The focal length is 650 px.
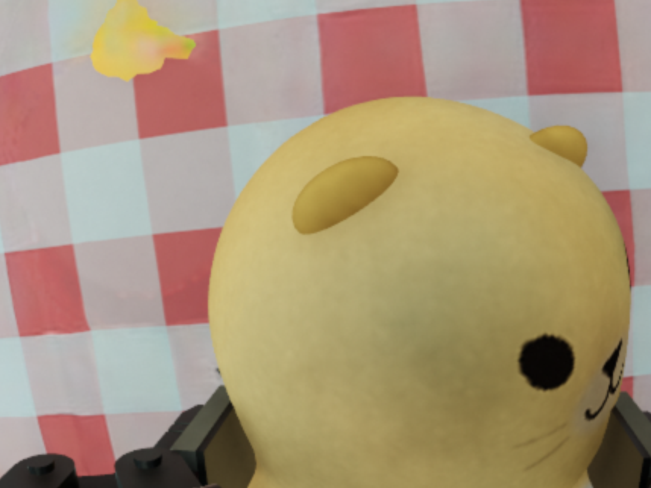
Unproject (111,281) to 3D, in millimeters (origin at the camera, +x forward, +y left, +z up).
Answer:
(279, 95, -15)

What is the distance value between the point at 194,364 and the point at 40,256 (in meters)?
0.09

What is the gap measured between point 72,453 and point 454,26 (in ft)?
0.86

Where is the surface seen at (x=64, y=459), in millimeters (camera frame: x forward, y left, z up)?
(105, 47, -37)

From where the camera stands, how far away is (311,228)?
0.351 ft

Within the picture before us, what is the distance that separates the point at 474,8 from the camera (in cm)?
24.2

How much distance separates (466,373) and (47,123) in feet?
0.78

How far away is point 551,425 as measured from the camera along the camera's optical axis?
0.11 m

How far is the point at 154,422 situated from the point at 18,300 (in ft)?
0.28

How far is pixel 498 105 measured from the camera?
246 millimetres

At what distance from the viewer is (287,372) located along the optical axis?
4.29 inches

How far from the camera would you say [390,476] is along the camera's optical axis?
10.9 centimetres

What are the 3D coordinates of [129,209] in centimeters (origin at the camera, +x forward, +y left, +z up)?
(27.3, 8.4, 1.5)

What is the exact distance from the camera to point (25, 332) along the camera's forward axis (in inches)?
11.36

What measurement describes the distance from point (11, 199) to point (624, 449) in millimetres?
271

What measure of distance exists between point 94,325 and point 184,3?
14.5 cm

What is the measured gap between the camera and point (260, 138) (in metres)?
0.26

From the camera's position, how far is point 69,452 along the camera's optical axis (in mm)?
295
